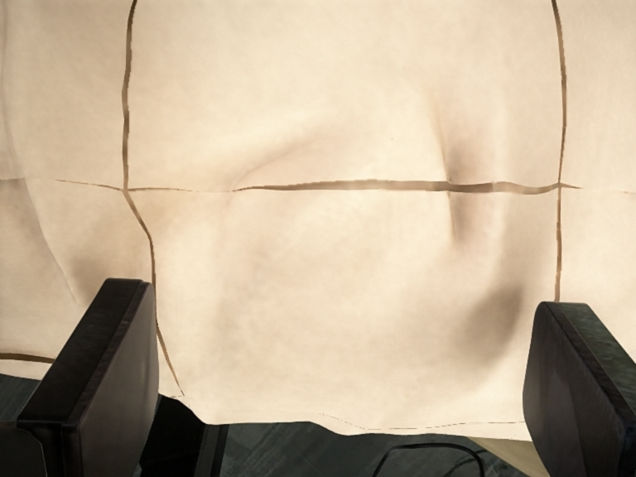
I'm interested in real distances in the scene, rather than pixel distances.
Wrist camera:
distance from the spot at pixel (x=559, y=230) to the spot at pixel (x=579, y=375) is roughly 3.8 cm
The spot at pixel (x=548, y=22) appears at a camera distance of 11.3 cm.
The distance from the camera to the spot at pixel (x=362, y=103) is 10.7 cm.
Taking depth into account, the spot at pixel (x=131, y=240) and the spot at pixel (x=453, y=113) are 6.0 cm apart.
